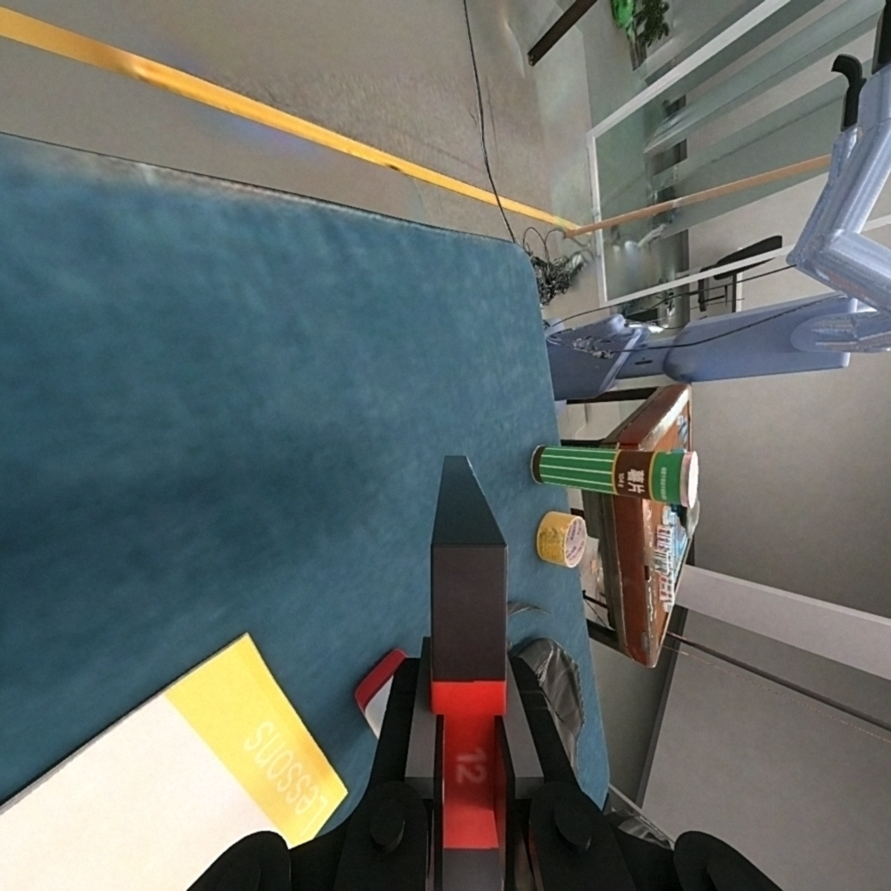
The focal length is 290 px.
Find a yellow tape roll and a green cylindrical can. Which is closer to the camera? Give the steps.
Yellow tape roll: at (556, 529), depth ≈ 48.1 cm
Green cylindrical can: at (589, 466), depth ≈ 40.7 cm
Depths: 40.7 < 48.1
Closer: green cylindrical can
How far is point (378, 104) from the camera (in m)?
1.098
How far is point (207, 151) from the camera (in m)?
0.773
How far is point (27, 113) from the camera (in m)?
0.585
